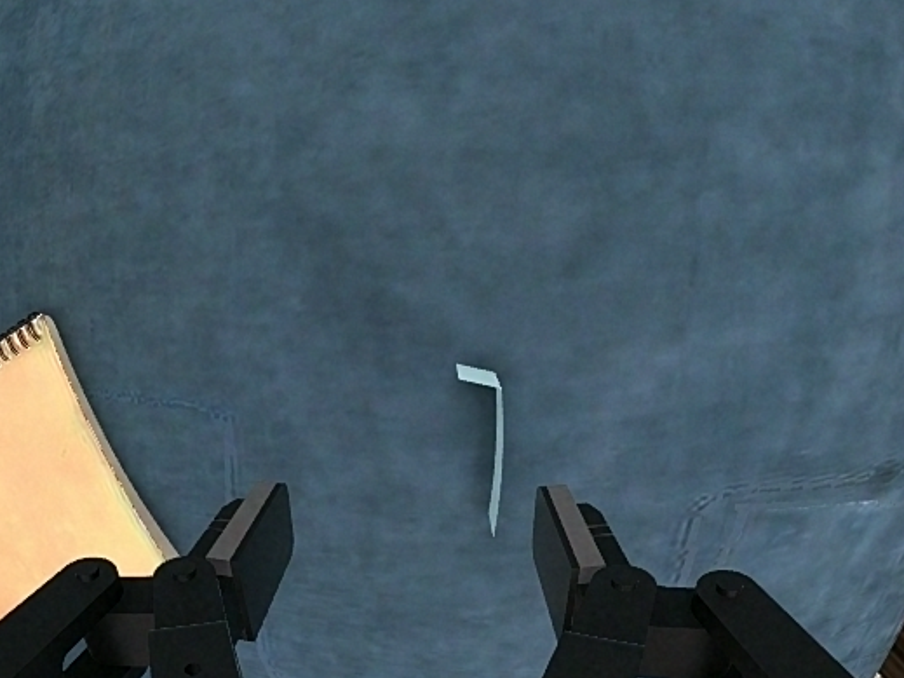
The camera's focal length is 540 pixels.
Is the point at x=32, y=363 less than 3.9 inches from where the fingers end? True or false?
False.
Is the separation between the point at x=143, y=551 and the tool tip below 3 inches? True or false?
False.
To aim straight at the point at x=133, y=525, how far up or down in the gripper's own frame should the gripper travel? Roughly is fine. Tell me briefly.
Just 2 inches down.
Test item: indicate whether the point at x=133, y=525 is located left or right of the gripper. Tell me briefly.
Left, as far as I can tell.
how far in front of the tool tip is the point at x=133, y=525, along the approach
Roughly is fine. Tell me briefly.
3 inches in the pointing direction.
